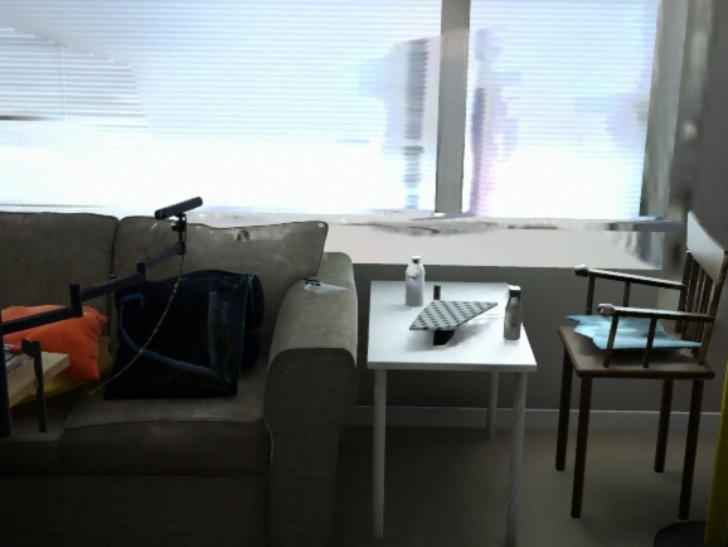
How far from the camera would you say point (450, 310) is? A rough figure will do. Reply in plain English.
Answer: The estimated depth of point (450, 310) from the camera is 3.5 m.
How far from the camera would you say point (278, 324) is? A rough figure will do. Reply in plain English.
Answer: The estimated depth of point (278, 324) from the camera is 3.4 m.
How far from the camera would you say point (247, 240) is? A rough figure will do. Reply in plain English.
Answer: The estimated depth of point (247, 240) from the camera is 3.6 m.
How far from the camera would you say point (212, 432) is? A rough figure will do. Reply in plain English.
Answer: The estimated depth of point (212, 432) from the camera is 3.1 m.
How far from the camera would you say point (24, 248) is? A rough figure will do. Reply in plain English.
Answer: The estimated depth of point (24, 248) from the camera is 3.6 m.
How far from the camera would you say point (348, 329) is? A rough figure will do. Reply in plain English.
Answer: The estimated depth of point (348, 329) from the camera is 3.2 m.
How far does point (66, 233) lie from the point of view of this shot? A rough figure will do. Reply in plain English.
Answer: Point (66, 233) lies at roughly 3.6 m from the camera.
